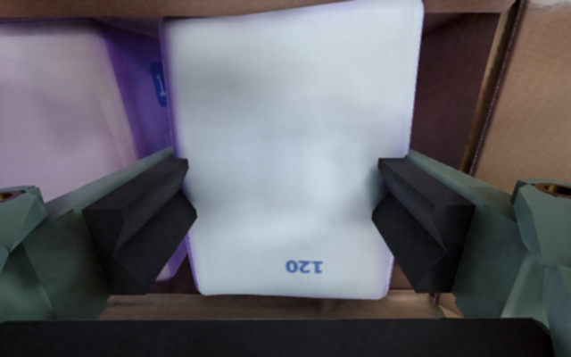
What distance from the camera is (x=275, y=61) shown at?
6.8cm

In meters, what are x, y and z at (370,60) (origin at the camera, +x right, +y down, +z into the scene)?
(0.023, -0.032, 0.066)

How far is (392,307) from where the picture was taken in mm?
102

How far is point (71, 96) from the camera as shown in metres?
0.078

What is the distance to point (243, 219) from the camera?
0.283ft

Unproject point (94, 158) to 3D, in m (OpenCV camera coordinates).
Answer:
(-0.066, -0.007, 0.086)

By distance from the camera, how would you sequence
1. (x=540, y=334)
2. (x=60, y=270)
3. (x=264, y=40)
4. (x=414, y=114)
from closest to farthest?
(x=540, y=334), (x=60, y=270), (x=264, y=40), (x=414, y=114)

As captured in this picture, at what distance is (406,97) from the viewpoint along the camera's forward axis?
0.226 ft

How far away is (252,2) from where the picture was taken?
0.204 feet

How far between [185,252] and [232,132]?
0.074 meters

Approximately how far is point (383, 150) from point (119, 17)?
8.8 cm

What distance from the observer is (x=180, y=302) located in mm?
105

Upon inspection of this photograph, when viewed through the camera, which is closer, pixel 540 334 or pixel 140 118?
pixel 540 334

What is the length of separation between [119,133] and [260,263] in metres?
0.066

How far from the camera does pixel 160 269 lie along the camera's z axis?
0.061m

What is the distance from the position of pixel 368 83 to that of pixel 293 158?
3.0 centimetres

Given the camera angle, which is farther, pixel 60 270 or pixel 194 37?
pixel 194 37
